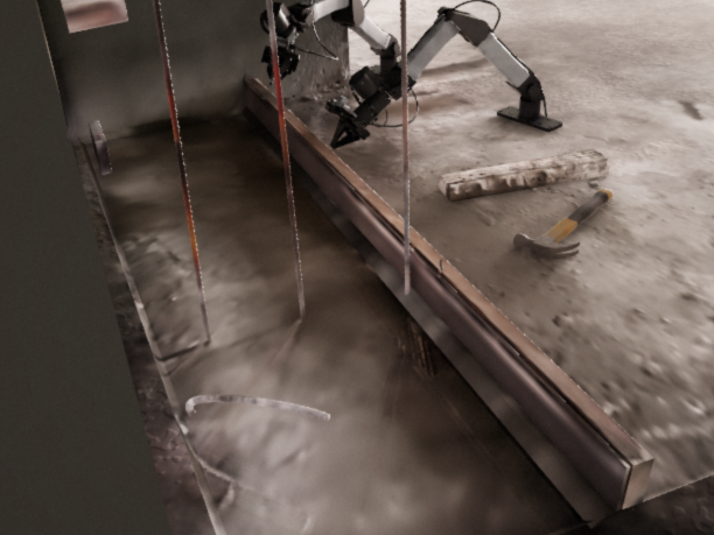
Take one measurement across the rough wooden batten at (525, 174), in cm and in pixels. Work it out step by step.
Actual size ≈ 44.4 cm
Endpoints: (440, 189), (607, 160)
Size in pixels = √((607 − 440)² + (189 − 160)²) = 169 px
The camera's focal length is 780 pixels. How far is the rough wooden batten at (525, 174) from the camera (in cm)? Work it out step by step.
Depth = focal length × actual size / size in pixels = 780 × 44.4 / 169 = 204.9 cm
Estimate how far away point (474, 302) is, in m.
1.384
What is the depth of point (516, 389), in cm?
126.9
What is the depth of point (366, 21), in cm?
253.3
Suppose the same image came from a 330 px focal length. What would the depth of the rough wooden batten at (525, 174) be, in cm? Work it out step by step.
Depth = focal length × actual size / size in pixels = 330 × 44.4 / 169 = 86.7 cm
